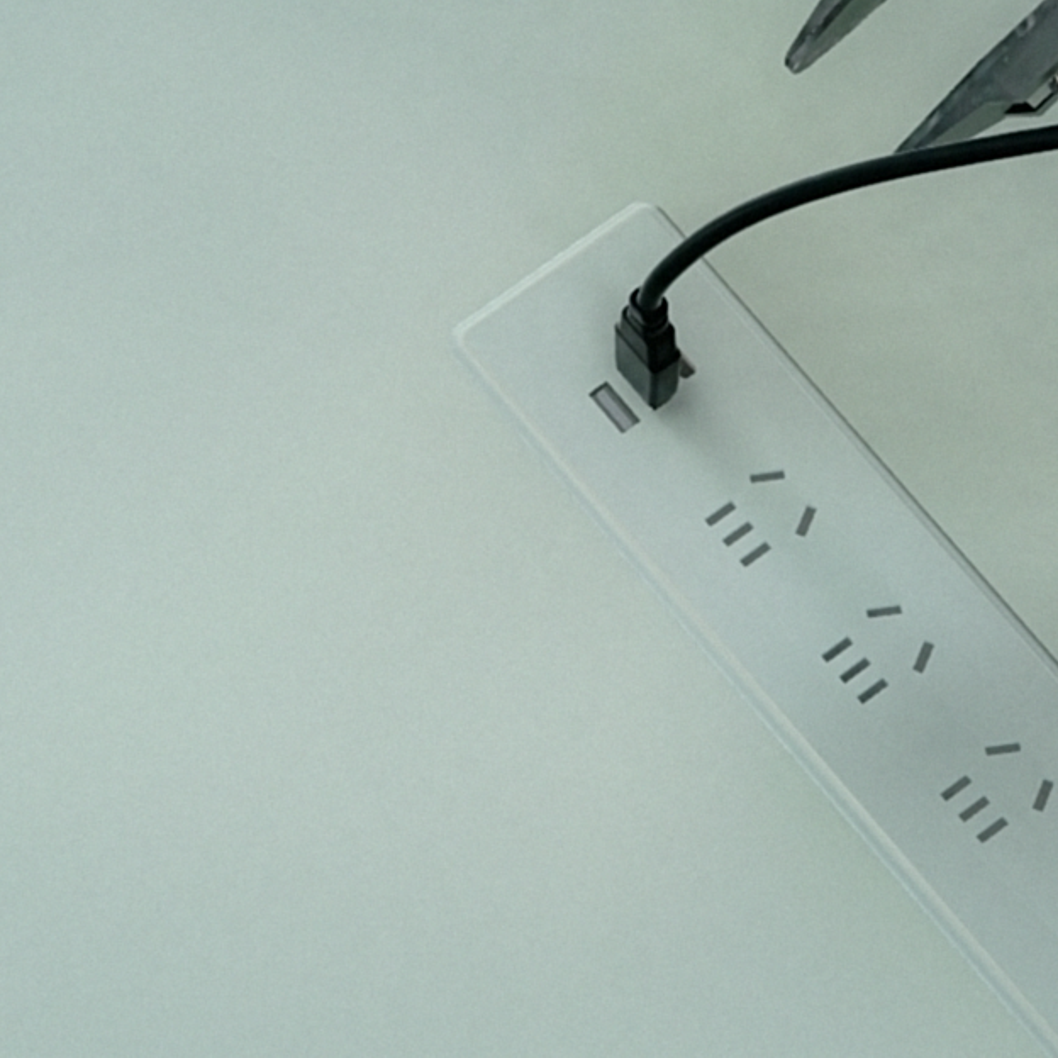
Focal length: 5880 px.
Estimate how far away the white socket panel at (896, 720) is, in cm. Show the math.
Actual span: about 6.1 cm
Edges: (819, 788), (1017, 615)
Span in the image = sqrt((1017 - 819)^2 + (788 - 615)^2) = 263 px
Distance = focal length * actual span / span in the image = 5880 * 6.1 / 263 = 136.4 cm
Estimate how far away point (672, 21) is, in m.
1.387
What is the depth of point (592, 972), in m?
1.290
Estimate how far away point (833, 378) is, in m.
1.350
